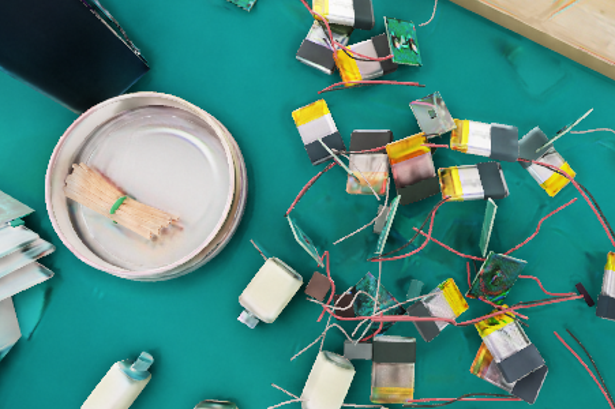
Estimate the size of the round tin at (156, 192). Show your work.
Actual size ≈ 9.3 cm
Edges: (57, 143), (235, 231)
Apparent size = √((235 - 57)² + (231 - 143)²) = 199 px
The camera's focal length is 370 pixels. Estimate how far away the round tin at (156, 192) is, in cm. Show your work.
Distance = focal length · actual size / apparent size = 370 · 9.3 / 199 = 17.3 cm
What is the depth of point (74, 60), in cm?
16.0
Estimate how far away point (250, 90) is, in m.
0.19
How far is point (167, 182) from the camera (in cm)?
18.6
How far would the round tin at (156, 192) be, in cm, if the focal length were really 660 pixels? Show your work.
Distance = focal length · actual size / apparent size = 660 · 9.3 / 199 = 30.8 cm
